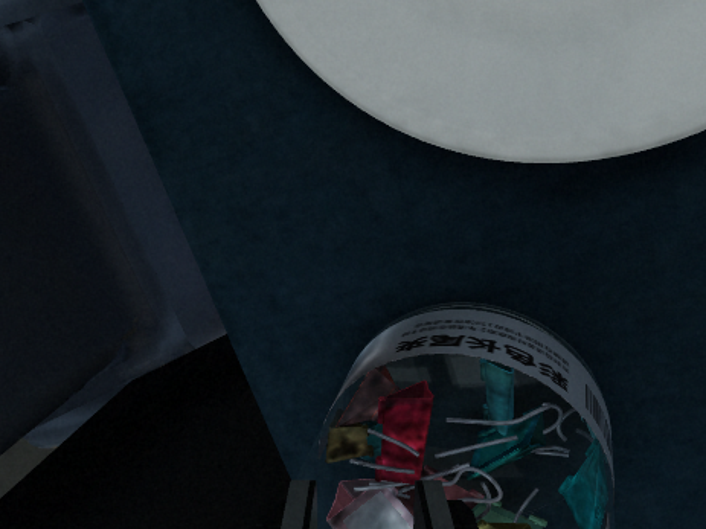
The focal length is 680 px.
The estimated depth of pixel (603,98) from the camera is 20 cm.
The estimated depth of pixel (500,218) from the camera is 23 cm.
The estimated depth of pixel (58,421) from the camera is 82 cm.
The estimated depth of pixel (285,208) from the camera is 25 cm.
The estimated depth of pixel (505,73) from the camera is 21 cm.
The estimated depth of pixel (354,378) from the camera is 23 cm.
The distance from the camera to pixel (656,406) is 24 cm.
